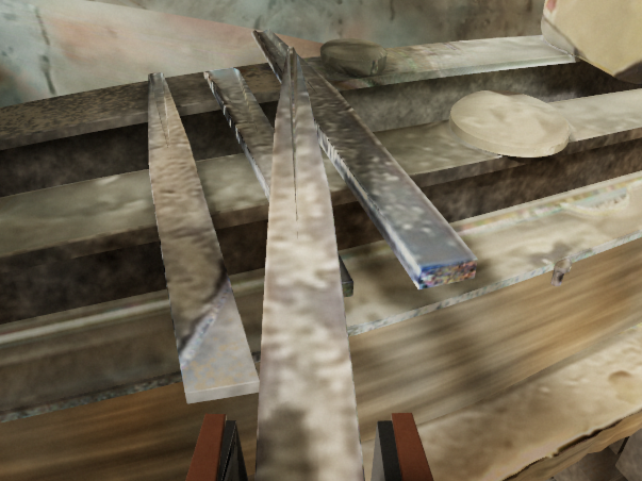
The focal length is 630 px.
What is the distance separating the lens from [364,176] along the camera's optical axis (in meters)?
0.321

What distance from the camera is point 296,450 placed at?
0.146 m

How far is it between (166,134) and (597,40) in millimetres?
382

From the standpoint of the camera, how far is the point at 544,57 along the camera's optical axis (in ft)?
1.774

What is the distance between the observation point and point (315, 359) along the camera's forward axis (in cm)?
16.7

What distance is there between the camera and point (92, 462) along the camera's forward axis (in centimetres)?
32.3

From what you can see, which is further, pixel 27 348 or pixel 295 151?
pixel 27 348

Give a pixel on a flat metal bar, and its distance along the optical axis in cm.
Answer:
[194, 247], 27.5 cm

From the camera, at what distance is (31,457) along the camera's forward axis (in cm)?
30.5

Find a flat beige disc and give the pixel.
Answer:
(478, 116)

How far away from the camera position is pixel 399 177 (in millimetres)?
320

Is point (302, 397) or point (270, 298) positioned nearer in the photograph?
point (302, 397)

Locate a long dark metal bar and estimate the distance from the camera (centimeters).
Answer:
[413,233], 27.8 centimeters

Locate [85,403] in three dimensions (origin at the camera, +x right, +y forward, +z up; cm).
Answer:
(-11.8, 29.9, -8.4)

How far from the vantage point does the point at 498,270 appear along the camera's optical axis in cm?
38.6

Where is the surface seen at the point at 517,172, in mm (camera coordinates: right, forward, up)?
(131, 405, 44)

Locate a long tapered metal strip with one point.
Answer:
(310, 433)

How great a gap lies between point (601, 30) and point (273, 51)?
0.945 ft

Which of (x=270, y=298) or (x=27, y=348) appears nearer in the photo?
(x=270, y=298)

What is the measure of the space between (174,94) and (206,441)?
14.57 inches

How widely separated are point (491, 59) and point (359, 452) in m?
0.457
